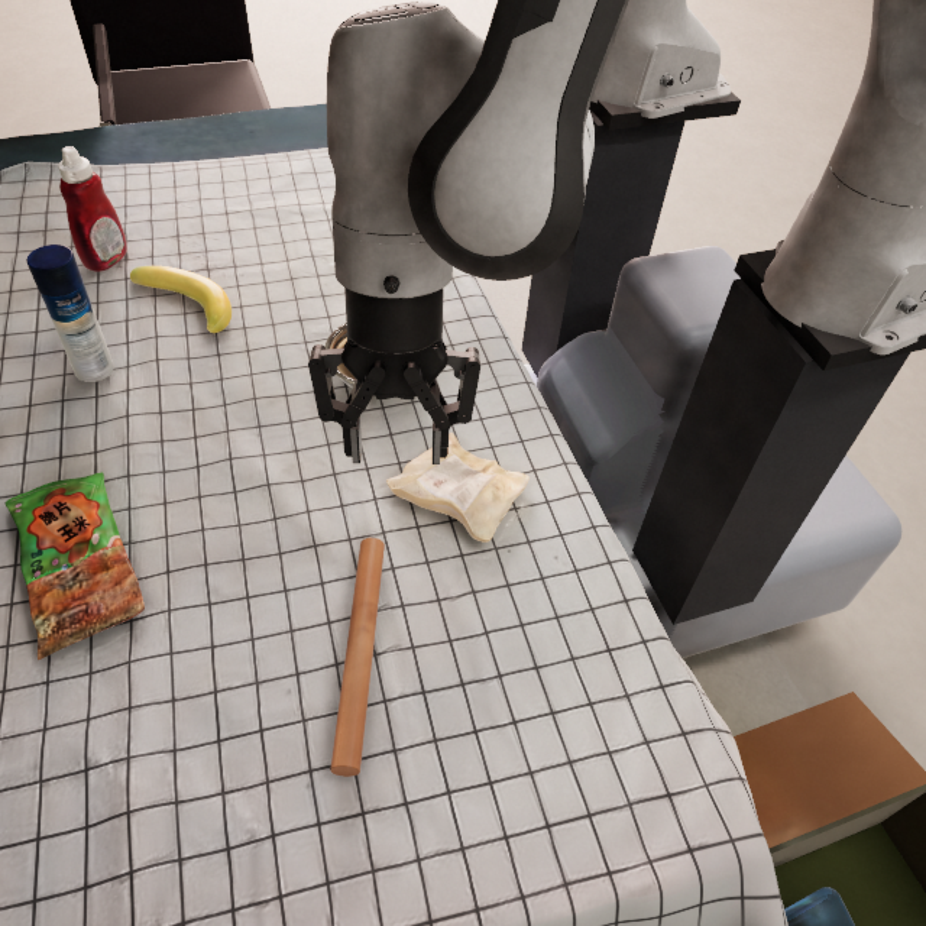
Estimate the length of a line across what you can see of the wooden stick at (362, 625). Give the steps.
True size ≈ 23.9 cm
Edge pixels: (344, 776), (374, 538)
Size in pixels = √((374 - 344)² + (776 - 538)²) = 240 px
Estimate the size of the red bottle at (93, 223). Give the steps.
True size ≈ 12.6 cm
Edge pixels: (80, 184), (109, 268)
Size in pixels = √((109 - 80)² + (268 - 184)²) = 89 px
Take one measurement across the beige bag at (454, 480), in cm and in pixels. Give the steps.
True size ≈ 12.7 cm
Edge pixels: (414, 458), (507, 511)
Size in pixels = √((507 - 414)² + (511 - 458)²) = 107 px
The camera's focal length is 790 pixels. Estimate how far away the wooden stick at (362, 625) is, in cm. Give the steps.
Distance = focal length × true size / size in pixels = 790 × 23.9 / 240 = 78.7 cm
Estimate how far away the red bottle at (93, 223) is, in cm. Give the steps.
Distance = focal length × true size / size in pixels = 790 × 12.6 / 89 = 111.8 cm
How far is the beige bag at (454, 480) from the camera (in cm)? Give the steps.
Distance = focal length × true size / size in pixels = 790 × 12.7 / 107 = 93.8 cm
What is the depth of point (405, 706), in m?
0.742
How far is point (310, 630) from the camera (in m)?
0.790
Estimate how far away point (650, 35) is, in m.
1.032
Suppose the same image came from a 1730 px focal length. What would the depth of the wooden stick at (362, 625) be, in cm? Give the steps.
Distance = focal length × true size / size in pixels = 1730 × 23.9 / 240 = 172.3 cm
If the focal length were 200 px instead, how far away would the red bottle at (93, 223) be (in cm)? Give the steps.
Distance = focal length × true size / size in pixels = 200 × 12.6 / 89 = 28.3 cm
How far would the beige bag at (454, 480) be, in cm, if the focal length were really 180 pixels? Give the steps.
Distance = focal length × true size / size in pixels = 180 × 12.7 / 107 = 21.4 cm
